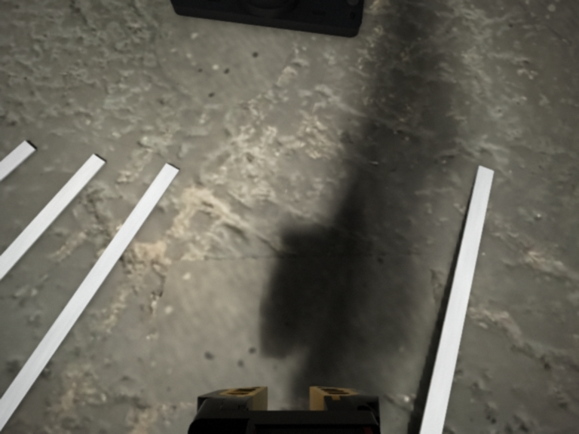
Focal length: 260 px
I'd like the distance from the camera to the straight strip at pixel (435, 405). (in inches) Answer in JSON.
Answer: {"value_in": 7.3}
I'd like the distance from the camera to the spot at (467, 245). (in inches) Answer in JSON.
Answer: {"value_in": 8.7}
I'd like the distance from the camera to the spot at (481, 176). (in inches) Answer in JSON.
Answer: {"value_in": 9.5}
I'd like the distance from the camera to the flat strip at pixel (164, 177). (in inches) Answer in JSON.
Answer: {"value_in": 9.4}
